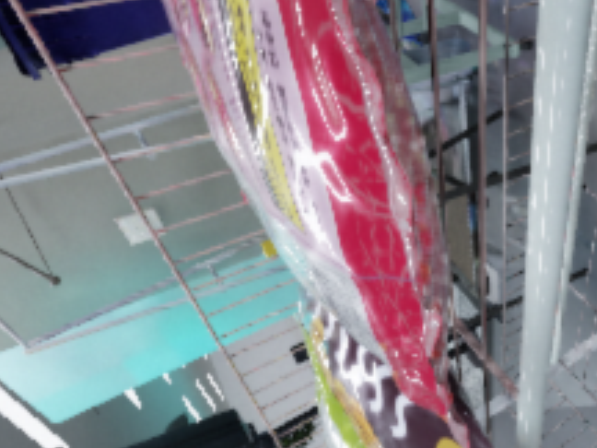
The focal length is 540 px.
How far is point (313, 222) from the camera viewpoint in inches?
6.31

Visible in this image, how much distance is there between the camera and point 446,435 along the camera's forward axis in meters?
0.21

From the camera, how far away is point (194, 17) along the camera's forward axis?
195mm

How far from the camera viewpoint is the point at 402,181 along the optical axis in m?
0.12

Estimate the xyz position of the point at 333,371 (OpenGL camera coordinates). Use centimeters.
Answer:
(2.4, -8.0, -30.1)

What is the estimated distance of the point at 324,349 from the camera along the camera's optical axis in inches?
12.19

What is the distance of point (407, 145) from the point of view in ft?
0.44

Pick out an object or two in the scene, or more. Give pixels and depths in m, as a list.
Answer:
- pink snack bag (280, 62): 0.135 m

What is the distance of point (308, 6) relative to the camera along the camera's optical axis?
0.372ft

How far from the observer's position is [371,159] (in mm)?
124
